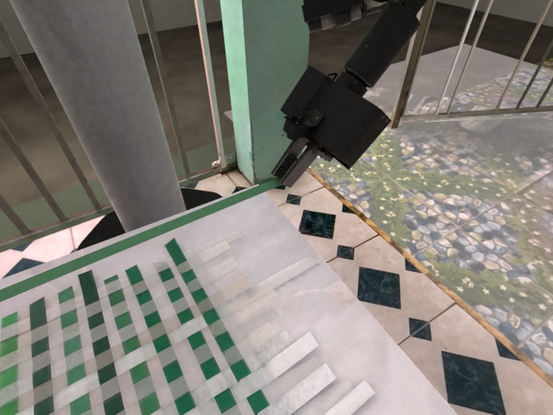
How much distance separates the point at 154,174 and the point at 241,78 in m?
0.476

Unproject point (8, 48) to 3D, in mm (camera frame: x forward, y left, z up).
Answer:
(787, 678, 403)

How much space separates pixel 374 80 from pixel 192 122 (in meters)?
1.730

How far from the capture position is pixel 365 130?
1.250 feet

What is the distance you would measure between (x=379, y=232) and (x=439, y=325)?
346 mm

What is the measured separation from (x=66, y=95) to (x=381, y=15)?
0.548 m

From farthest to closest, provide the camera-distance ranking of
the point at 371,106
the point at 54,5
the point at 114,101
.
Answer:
the point at 114,101 → the point at 54,5 → the point at 371,106

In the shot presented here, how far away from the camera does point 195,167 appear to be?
1.387 meters

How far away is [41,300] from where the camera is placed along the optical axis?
393 mm

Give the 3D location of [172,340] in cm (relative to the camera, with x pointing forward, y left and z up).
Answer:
(35.8, 11.8, -15.2)

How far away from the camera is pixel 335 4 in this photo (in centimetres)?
64.4

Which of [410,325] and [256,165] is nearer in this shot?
[410,325]

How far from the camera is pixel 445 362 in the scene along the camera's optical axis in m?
0.802

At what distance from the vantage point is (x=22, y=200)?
145.4cm

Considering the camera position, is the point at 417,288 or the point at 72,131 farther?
the point at 72,131

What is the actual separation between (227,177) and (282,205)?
290mm

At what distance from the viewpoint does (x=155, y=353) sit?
0.348 meters

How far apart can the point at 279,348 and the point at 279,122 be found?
36.94 inches

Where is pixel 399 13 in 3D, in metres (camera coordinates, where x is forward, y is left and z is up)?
(0.376, -0.145, 0.227)

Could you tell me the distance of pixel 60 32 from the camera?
49.8 cm

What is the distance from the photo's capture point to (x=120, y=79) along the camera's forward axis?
0.578 m

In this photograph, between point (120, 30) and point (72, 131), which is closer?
point (120, 30)

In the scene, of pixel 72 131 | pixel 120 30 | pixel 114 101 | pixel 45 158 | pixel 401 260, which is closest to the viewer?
pixel 120 30
